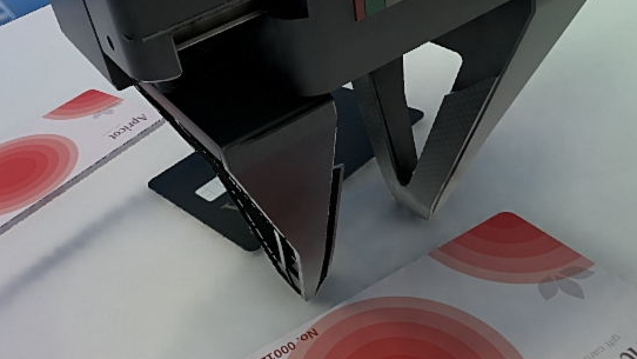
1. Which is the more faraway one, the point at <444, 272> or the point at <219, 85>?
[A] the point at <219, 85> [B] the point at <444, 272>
B
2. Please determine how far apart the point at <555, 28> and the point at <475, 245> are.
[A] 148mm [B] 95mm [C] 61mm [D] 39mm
C
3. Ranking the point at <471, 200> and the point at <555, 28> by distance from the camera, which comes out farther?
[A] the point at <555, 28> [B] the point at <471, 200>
B
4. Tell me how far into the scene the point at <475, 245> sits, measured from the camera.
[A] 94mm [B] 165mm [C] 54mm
B
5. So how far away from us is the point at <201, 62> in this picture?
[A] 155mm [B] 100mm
B
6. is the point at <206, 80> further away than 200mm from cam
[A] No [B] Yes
A
